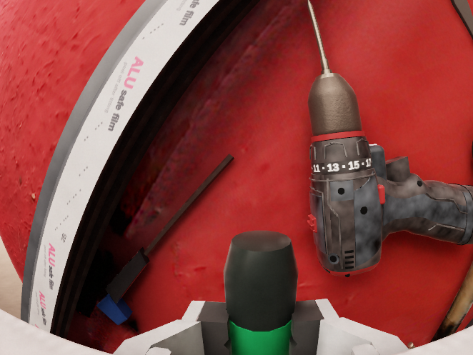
> left/right + up/down from the tool axis to the dark grey scissors
Needs 0.235 metres right and 0.262 metres up to point at the dark grey scissors.
> how far till the fingertips are even with the dark grey scissors
0.073 metres more.
